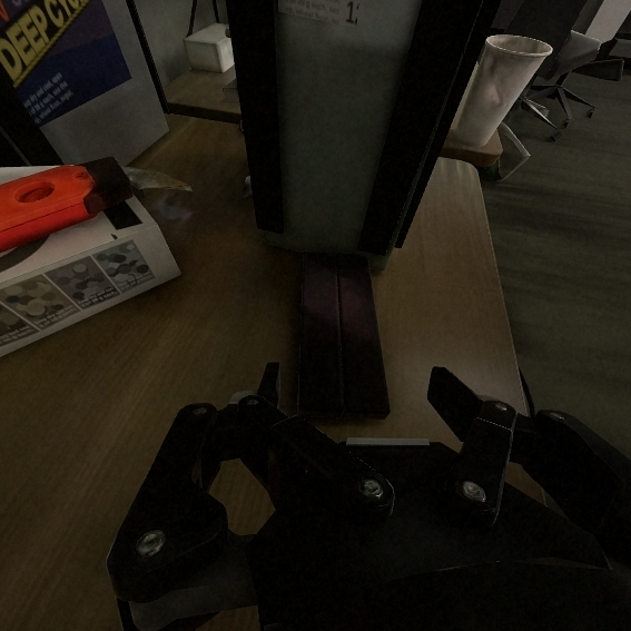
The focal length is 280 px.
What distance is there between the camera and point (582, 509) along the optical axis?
0.296 feet

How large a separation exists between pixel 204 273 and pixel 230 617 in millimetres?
248

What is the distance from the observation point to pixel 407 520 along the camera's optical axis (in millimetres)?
66

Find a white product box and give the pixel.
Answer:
[126, 245]

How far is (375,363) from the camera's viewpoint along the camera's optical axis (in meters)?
0.209

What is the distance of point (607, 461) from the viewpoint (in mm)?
86

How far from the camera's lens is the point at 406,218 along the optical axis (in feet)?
0.783

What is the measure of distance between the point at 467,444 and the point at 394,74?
198 mm

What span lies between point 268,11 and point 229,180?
22.9 cm

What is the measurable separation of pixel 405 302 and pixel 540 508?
0.207 metres

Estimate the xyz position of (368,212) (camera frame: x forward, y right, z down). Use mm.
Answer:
(234, 44, -85)

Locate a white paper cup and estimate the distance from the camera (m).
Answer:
(491,92), 0.399 m

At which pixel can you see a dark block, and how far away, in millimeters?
(341, 360), 210 millimeters

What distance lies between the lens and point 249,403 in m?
0.107

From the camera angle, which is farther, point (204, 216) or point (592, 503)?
point (204, 216)

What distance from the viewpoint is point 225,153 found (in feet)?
1.342

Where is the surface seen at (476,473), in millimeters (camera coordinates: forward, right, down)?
(74, 43, 43)

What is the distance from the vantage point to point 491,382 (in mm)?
224

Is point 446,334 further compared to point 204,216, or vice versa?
point 204,216

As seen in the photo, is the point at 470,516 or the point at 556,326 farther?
the point at 556,326
